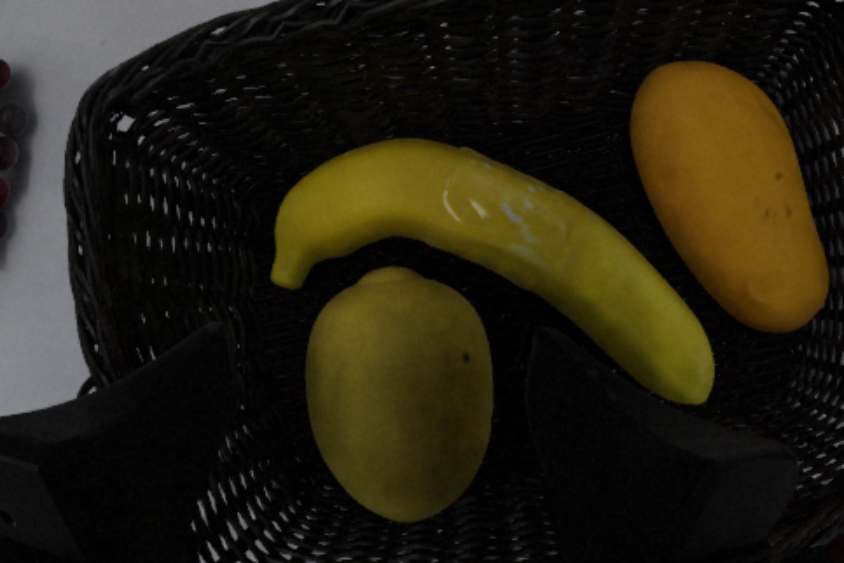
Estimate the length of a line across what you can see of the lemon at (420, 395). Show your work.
Actual size ≈ 5.8 cm
Endpoints: (305, 395), (492, 395)
Size in the image = 492 − 305 = 187 px
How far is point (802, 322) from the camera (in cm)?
15.7
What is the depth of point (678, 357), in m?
0.155
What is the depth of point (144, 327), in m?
0.147
